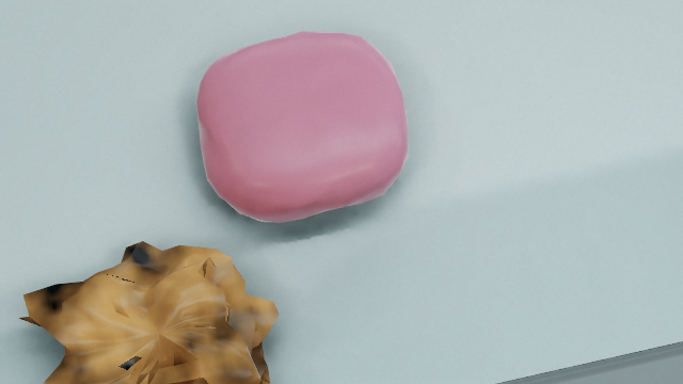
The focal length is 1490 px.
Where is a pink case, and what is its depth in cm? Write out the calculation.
Location: (284, 139)
Opposite edges: (201, 151), (403, 98)
Apparent size = sqrt((403 - 201)**2 + (151 - 98)**2) = 209 px
True size ~ 8.4 cm
Depth = focal length * true size / apparent size = 1490 * 8.4 / 209 = 59.9 cm
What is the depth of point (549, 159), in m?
0.626
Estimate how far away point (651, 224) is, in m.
0.614
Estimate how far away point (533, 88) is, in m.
0.640
